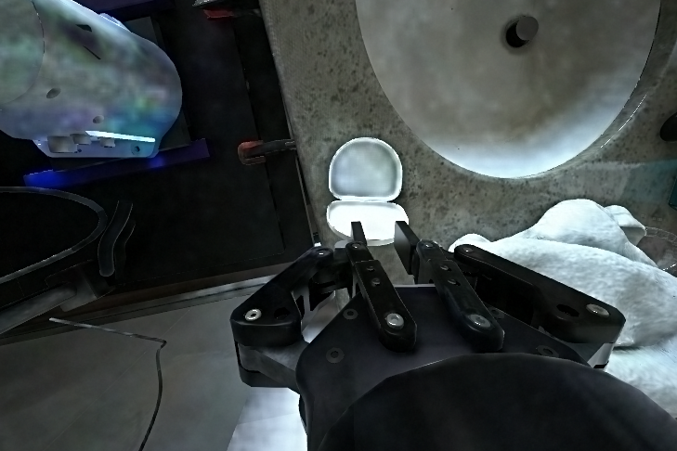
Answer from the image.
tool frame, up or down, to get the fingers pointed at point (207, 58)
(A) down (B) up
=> B
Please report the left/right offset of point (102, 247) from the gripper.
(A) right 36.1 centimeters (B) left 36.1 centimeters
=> B
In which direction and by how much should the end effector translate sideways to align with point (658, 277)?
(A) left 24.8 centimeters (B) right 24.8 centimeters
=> B
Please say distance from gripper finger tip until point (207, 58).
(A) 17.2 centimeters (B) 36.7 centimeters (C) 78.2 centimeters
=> B
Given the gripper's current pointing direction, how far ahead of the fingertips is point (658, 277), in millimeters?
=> 15 millimeters.
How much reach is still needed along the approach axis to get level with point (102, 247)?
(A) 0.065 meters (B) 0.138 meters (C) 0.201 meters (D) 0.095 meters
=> B
